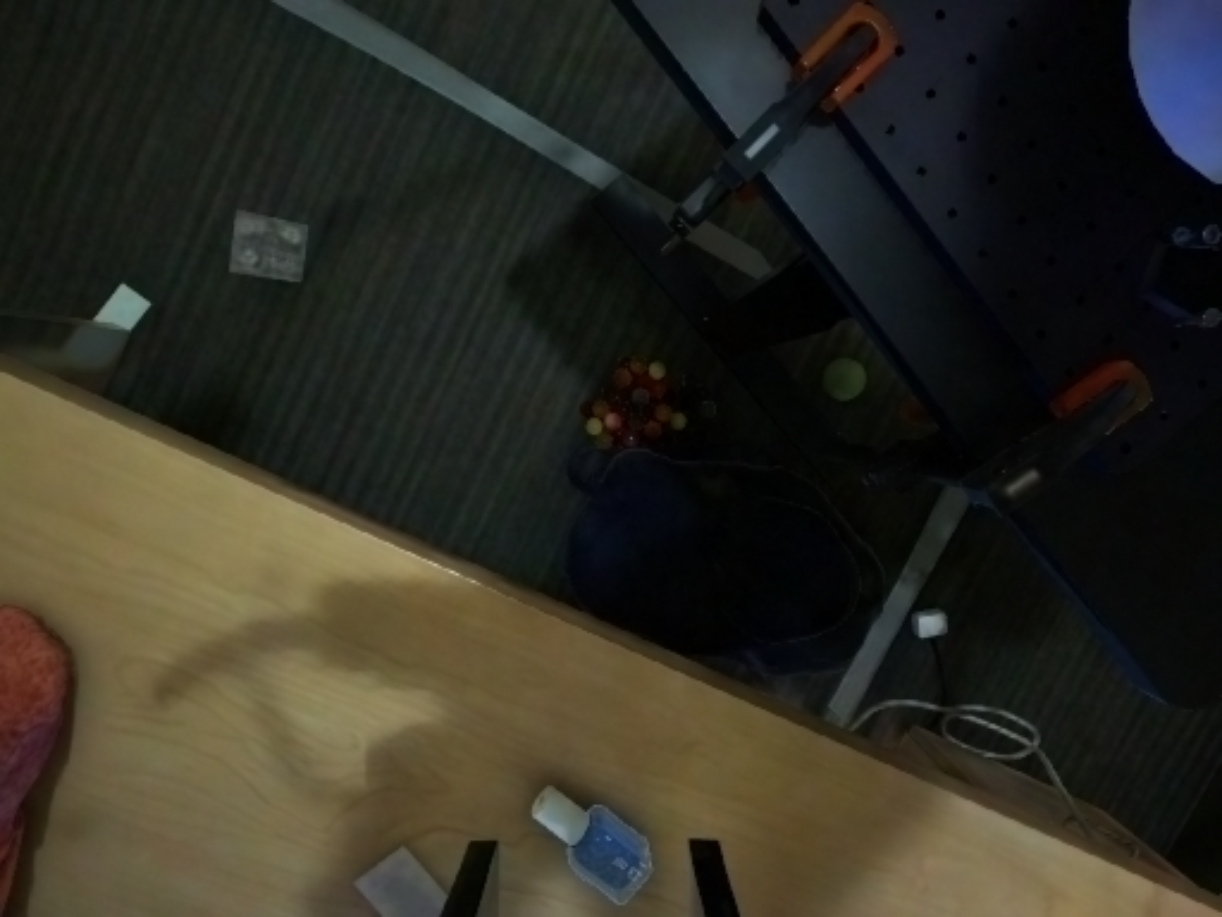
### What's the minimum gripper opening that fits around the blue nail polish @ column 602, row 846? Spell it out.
Four centimetres.

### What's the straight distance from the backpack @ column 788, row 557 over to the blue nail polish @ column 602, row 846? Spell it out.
Sixty-six centimetres.

